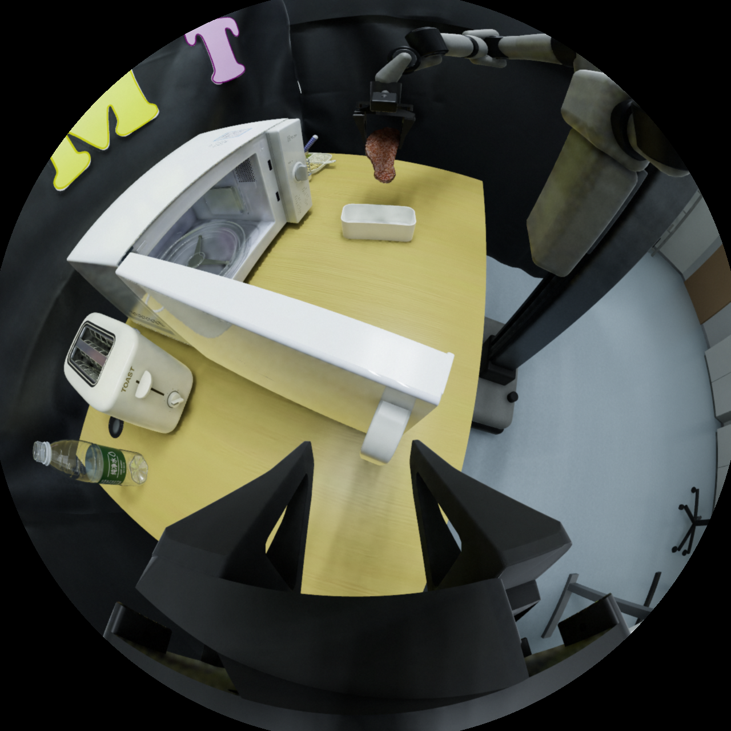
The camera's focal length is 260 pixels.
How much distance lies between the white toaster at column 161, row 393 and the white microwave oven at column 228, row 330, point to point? Around 25.7 centimeters.
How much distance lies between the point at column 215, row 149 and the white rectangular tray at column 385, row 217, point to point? Around 39.2 centimeters.
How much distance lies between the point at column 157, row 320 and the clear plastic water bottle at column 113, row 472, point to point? Around 26.0 centimeters.
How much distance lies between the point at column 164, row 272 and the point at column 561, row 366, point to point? Around 161.5 centimeters.
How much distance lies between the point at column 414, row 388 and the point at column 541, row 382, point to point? Around 133.7 centimeters.
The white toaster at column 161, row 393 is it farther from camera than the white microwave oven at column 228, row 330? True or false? True.
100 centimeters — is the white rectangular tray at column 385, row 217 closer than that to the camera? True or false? True.
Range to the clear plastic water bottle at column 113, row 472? Around 24.3 centimeters.
